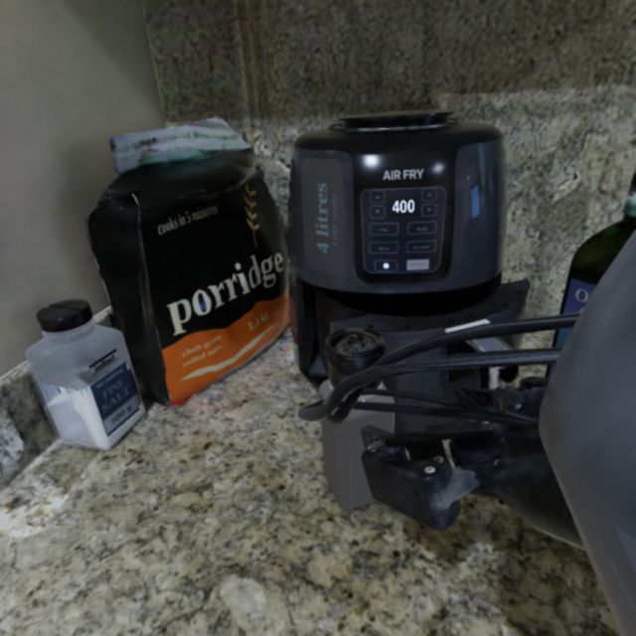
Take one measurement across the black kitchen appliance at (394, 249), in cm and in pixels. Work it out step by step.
Actual span ~ 24.4 cm
Opposite edges: (288, 249), (504, 249)
Apparent span = 504 - 288 = 216 px
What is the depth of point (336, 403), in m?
0.15
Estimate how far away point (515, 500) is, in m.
0.20
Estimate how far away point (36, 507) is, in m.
0.45
